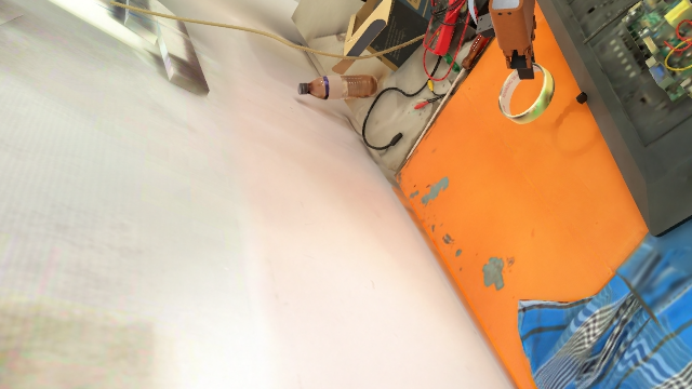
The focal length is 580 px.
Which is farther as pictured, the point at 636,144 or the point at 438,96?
the point at 438,96

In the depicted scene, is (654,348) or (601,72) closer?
(654,348)

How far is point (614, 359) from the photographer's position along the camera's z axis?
69.4 cm

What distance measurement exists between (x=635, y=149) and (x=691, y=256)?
147 mm

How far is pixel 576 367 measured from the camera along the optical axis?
2.400 ft

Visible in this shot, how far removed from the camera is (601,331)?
0.720 metres

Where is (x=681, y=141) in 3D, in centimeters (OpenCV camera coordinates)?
(39.0, -6.2, 67.8)

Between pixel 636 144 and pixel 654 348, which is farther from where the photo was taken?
pixel 636 144

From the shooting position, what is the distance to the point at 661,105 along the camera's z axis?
0.729 metres

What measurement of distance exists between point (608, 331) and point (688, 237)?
14.5 cm

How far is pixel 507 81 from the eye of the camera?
0.888m

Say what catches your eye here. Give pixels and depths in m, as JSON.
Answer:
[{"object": "plastic bottle", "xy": [346, 83], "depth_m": 1.434}, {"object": "red multimeter", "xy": [438, 21], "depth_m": 1.207}, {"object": "cream masking tape roll", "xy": [543, 102], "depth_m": 0.823}, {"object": "black cable", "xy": [393, 143], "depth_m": 1.317}, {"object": "red handled screwdriver", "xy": [468, 62], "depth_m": 1.163}]

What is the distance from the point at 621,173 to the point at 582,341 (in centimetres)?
22.5

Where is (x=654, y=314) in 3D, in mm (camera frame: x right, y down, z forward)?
(355, 139, 671)

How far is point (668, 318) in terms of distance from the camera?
656 millimetres

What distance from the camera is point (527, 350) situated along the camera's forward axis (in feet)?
2.654

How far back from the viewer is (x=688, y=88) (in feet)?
2.255

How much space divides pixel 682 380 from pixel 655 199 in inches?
8.06
